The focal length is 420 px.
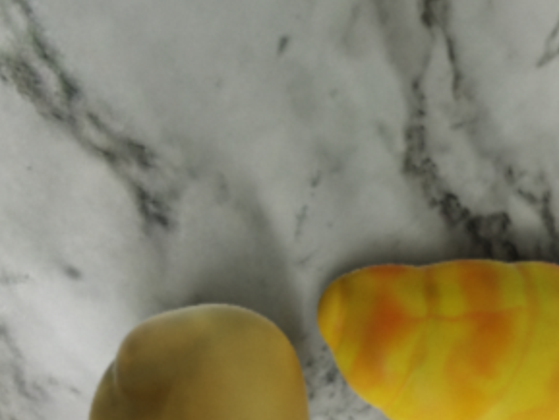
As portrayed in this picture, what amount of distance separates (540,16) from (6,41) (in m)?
0.157

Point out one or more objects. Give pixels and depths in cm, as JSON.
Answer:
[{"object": "cream round bread", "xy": [190, 395], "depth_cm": 7.7}, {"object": "yellow croissant", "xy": [532, 390], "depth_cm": 12.4}]

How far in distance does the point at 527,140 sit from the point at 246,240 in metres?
0.094

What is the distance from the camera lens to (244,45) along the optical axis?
5.37 inches

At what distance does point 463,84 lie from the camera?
150 mm

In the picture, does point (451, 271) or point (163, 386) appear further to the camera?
point (451, 271)

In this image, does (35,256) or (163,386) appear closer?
(163,386)

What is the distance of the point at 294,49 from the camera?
13.9 centimetres

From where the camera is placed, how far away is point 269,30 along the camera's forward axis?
0.138m

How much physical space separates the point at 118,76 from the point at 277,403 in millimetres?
105

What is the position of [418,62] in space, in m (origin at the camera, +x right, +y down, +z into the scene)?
(0.038, -0.040, 0.147)

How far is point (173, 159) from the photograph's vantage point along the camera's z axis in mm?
132

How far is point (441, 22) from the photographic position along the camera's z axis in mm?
148

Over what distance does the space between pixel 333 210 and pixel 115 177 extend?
71 millimetres

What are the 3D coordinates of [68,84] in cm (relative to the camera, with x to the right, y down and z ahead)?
(-6.5, -3.5, 12.6)

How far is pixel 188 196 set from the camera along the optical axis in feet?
0.438

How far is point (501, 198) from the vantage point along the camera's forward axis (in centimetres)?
15.4
